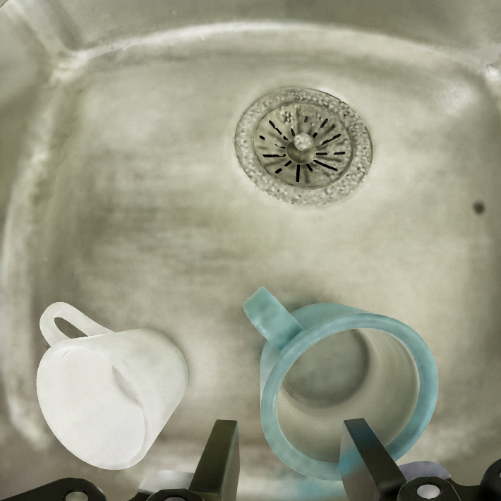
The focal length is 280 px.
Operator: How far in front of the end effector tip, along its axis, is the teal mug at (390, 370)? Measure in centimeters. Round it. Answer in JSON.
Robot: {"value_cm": 7}
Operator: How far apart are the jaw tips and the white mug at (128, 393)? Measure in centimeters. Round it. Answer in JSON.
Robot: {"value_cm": 16}
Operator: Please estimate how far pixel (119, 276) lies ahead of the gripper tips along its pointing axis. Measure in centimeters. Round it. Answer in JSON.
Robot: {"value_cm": 11}
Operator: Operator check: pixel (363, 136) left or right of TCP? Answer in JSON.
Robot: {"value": "right"}
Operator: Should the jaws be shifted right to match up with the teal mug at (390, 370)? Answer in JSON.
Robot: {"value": true}
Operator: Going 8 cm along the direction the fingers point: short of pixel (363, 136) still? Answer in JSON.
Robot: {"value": true}
